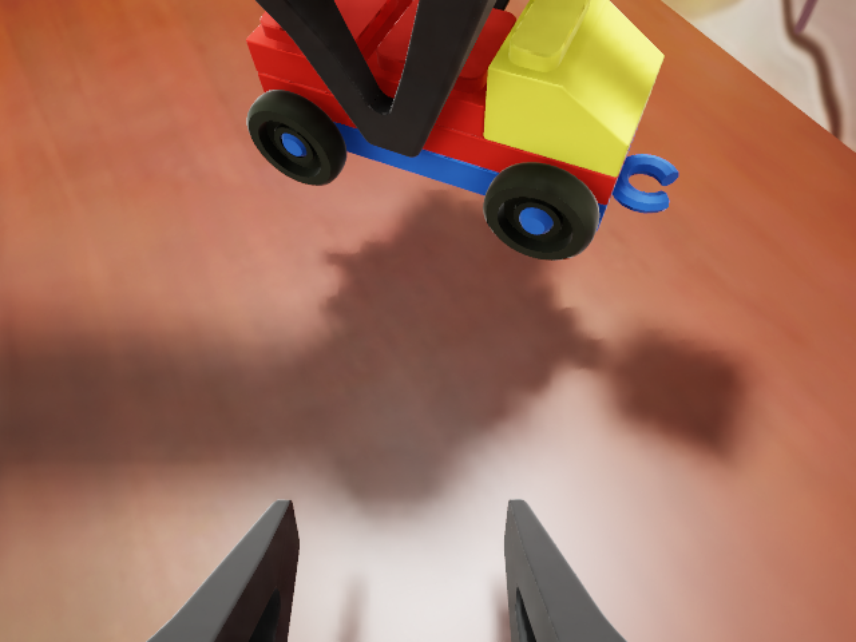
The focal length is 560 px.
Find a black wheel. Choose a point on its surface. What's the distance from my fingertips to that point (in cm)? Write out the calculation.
Where the fingertips would meet: at (401, 519), depth ≈ 10.9 cm
Black wheel: at (573, 217), depth ≈ 12.7 cm
Forward = object depth − fingertip depth = 12.7 − 10.9 = 1.8 cm
Right of the fingertips ≈ 3.8 cm
Down from the fingertips ≈ -6.3 cm
Straight-line distance = √(forward² + right² + down²) = √(1.8² + 3.8² + (-6.3)²) = 7.6 cm
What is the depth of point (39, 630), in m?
0.180
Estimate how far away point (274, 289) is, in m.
0.239
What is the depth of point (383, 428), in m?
0.208
